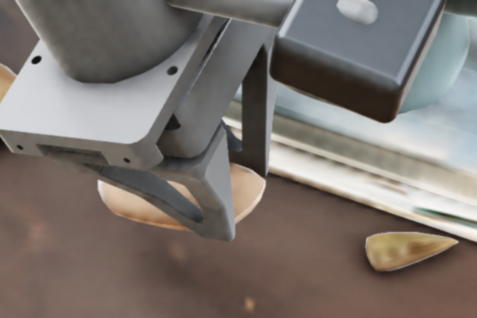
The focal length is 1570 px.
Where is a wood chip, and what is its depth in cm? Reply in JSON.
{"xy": [419, 244], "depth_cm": 63.2}
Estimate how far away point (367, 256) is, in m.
0.64
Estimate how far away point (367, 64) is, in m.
0.46
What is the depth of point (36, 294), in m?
0.64
